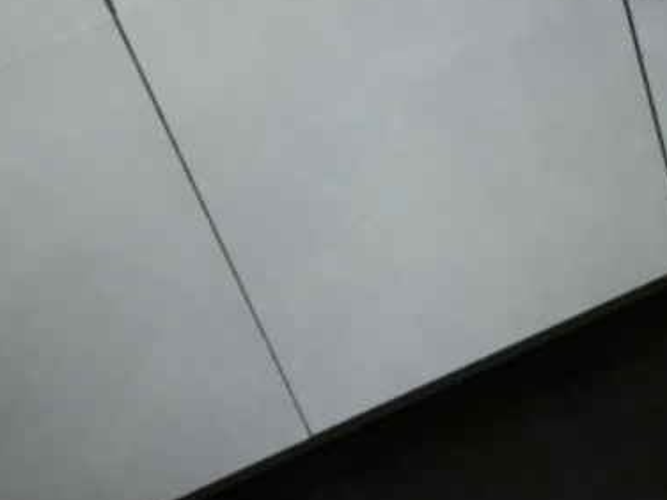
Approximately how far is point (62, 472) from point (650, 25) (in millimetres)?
708

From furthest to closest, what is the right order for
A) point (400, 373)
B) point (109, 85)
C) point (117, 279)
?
1. point (400, 373)
2. point (117, 279)
3. point (109, 85)

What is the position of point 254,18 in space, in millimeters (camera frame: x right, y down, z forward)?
(-68, -198, 1725)

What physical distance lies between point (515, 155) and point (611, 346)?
34.1cm

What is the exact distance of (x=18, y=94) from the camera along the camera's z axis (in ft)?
5.582

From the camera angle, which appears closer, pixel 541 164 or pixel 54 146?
pixel 54 146

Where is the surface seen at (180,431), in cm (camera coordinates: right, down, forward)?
(-15.0, 17.8, 198.1)

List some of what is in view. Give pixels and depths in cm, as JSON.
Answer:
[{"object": "cupboard door", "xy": [11, 240], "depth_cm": 178.7}, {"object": "cabinet door", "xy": [371, 199], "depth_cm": 188.1}]

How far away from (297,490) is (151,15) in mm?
646

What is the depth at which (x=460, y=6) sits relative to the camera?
5.839 ft

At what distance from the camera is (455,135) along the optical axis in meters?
1.865

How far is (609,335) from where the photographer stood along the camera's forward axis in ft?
7.097

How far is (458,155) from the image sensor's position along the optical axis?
6.167 feet

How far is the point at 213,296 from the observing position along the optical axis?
1.893 metres

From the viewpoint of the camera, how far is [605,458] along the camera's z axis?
6.707ft

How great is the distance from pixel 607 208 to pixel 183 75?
47.6 cm

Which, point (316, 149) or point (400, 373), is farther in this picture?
point (400, 373)

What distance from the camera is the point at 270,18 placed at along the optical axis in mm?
1730
